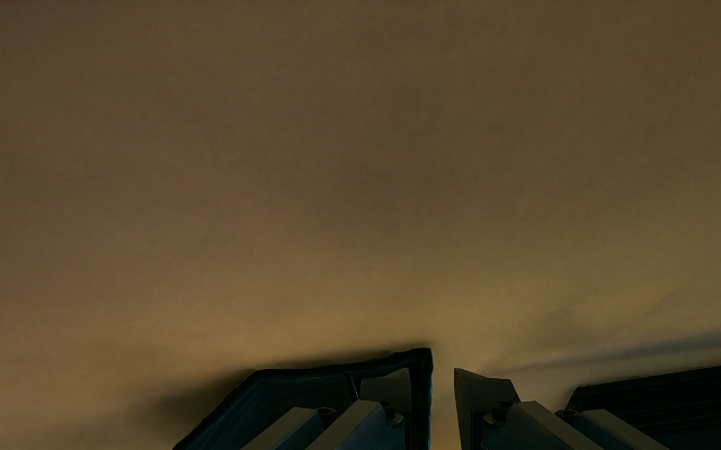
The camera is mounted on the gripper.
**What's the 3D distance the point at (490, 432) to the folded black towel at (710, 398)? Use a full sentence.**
From the point at (490, 432) to the folded black towel at (710, 398) it is 34.1 cm.

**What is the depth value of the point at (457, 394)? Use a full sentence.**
The camera sees the point at (457, 394) at a depth of 21.1 cm.

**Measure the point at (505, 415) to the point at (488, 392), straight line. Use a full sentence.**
The real-world distance between the point at (505, 415) and the point at (488, 392) is approximately 2.5 cm.

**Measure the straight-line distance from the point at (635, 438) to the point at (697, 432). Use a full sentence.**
distance from the point at (635, 438) to the point at (697, 432) is roughly 36.7 cm

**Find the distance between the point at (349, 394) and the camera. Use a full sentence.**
The point at (349, 394) is at a depth of 33.5 cm.

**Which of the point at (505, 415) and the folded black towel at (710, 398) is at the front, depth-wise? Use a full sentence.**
In the depth comparison of the point at (505, 415) and the folded black towel at (710, 398), the closer one is the point at (505, 415).

